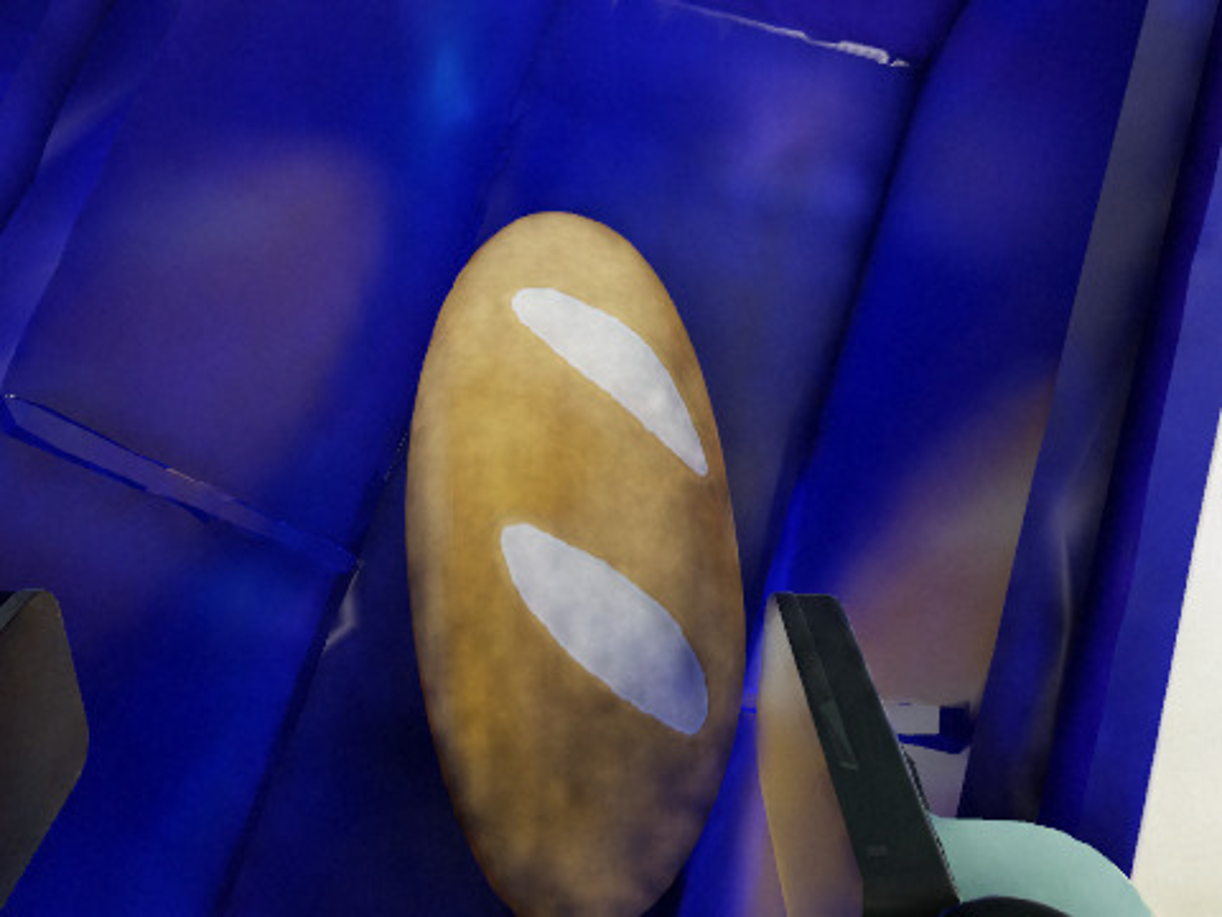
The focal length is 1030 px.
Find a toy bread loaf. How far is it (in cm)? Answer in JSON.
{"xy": [619, 627], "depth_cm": 17.7}
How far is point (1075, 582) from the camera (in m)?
0.104
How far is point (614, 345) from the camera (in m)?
0.192
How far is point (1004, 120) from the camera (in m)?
0.162
